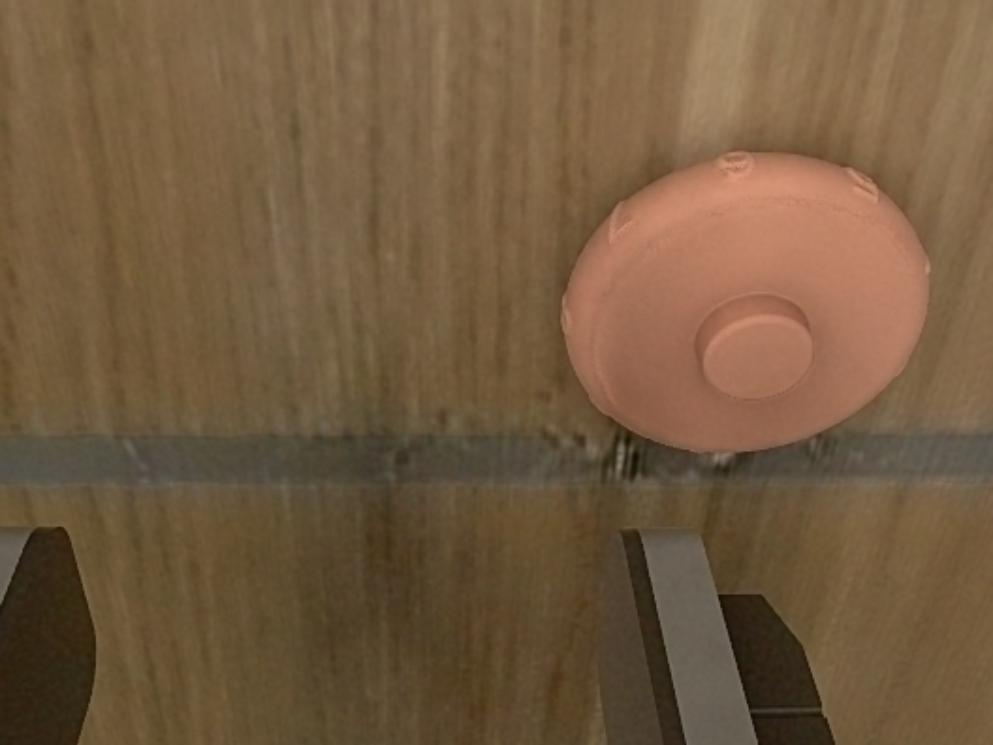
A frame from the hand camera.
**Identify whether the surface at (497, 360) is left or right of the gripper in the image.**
right

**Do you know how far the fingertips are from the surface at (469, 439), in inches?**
8.3

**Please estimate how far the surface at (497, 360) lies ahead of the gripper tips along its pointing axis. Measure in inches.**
6.3

